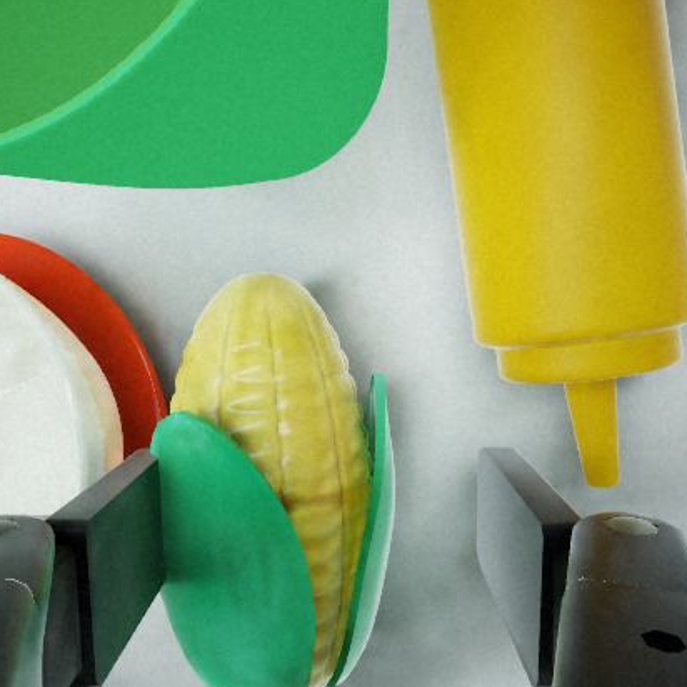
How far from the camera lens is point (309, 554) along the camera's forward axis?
10.1cm

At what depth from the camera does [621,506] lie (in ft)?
0.39

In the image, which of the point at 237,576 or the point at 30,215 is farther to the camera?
the point at 30,215

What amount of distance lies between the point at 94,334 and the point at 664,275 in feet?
0.37

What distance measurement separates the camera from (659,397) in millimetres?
117

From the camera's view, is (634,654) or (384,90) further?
(384,90)

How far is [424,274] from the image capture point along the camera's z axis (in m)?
0.13

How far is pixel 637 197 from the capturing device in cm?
8.5

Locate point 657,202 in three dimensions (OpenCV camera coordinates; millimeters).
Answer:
(44, -20, 86)

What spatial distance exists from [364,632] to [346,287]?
6.8 cm

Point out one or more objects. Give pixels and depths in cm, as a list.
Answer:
- toy corn [310, 549]: 10.1 cm
- yellow squeeze bottle [552, 180]: 8.6 cm

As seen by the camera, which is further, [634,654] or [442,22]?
[442,22]

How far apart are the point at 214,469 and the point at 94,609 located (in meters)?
0.03

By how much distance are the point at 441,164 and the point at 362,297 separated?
3.1cm

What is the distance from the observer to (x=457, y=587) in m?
0.13

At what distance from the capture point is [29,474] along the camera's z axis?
148 millimetres

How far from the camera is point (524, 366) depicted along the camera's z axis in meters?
0.10

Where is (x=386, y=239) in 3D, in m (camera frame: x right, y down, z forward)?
(0.009, -0.022, 0.129)
